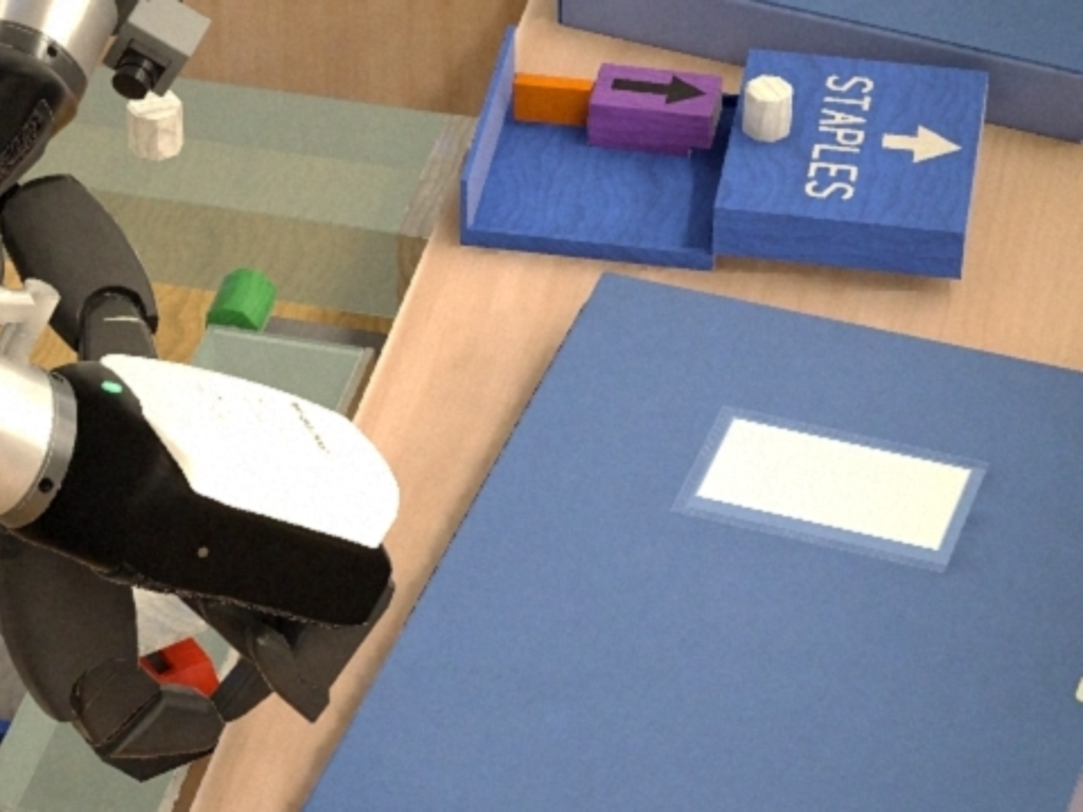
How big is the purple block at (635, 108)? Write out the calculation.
True size ≈ 5.3 cm
Edge pixels: (589, 103), (719, 118)
Apparent size = sqrt((719 - 589)^2 + (118 - 103)^2) = 131 px
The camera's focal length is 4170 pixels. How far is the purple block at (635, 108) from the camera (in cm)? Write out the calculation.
Depth = focal length * true size / apparent size = 4170 * 5.3 / 131 = 168.7 cm
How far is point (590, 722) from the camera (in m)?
1.371
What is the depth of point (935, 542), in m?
1.440
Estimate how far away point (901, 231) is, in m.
1.596
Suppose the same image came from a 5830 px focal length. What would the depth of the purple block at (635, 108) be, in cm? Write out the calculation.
Depth = focal length * true size / apparent size = 5830 * 5.3 / 131 = 235.9 cm
